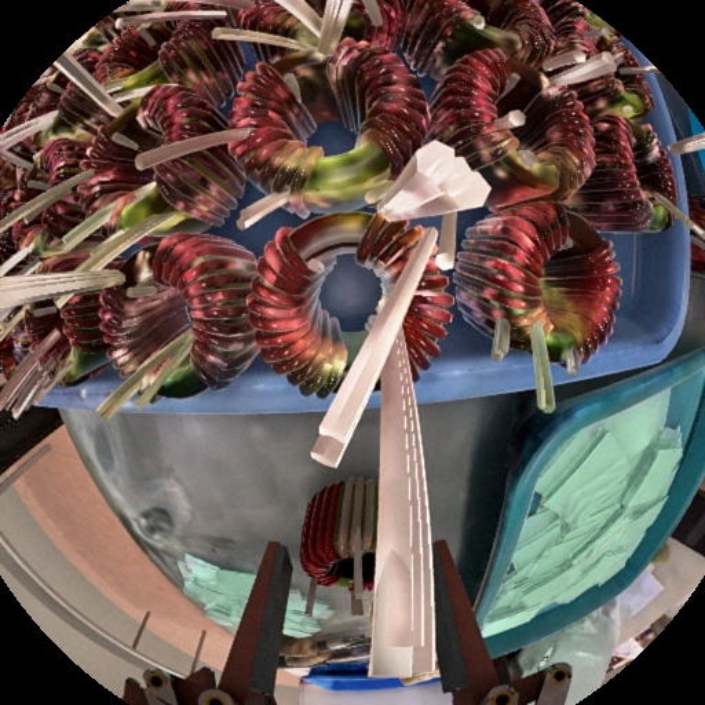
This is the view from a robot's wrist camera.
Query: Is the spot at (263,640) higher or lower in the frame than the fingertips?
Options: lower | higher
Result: lower
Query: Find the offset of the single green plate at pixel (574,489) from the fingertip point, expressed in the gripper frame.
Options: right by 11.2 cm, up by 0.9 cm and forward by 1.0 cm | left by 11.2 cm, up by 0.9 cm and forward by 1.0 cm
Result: right by 11.2 cm, up by 0.9 cm and forward by 1.0 cm
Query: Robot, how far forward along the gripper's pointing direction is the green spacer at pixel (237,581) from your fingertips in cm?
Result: 1.9 cm
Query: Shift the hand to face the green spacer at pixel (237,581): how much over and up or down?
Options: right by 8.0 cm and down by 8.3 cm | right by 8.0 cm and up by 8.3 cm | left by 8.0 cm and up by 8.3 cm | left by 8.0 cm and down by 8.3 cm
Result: left by 8.0 cm and down by 8.3 cm
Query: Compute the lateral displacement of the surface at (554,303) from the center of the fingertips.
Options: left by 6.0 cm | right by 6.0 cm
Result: right by 6.0 cm
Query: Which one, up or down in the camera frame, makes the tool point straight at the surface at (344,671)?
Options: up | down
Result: down
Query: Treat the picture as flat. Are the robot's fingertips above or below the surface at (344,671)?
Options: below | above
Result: above
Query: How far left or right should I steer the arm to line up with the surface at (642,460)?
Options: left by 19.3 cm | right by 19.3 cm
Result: right by 19.3 cm
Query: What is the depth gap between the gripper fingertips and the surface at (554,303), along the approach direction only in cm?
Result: 0.6 cm
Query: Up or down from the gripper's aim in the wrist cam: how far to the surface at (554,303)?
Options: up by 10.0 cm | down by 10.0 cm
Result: up by 10.0 cm
